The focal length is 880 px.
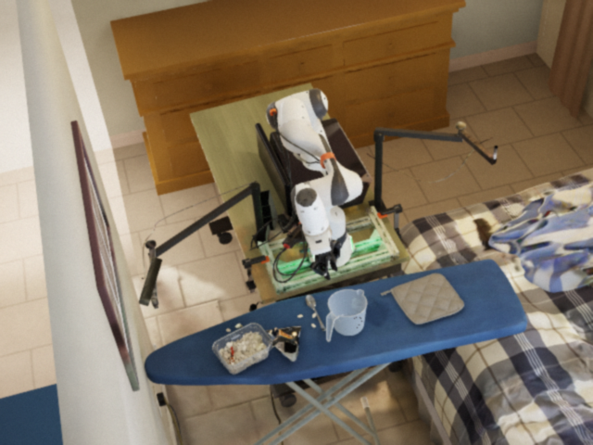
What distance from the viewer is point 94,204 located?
247.4cm

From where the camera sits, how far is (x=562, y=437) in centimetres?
293.5

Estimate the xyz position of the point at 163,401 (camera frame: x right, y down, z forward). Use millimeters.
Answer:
(-504, 680, 3326)

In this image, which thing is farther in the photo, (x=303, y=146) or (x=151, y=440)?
(x=303, y=146)

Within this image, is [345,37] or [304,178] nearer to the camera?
[304,178]

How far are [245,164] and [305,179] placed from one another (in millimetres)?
455

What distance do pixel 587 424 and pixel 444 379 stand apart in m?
0.57

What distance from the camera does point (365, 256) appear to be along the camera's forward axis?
3395 mm

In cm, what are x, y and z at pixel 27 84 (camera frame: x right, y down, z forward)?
(-50.2, -25.7, 163.7)

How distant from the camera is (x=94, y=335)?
5.639 ft

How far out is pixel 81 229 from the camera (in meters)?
1.99

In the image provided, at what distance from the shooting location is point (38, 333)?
4308 mm

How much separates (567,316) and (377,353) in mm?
800

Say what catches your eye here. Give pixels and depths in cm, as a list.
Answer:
- beige quilted mat (432,306): 311.7 cm
- translucent plastic jug (340,309): 310.0 cm
- black snack bag (289,347): 303.2 cm

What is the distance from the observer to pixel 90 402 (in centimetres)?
141.6

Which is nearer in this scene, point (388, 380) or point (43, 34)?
point (43, 34)

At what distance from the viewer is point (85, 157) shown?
2.53 metres

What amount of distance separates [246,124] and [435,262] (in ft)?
3.76
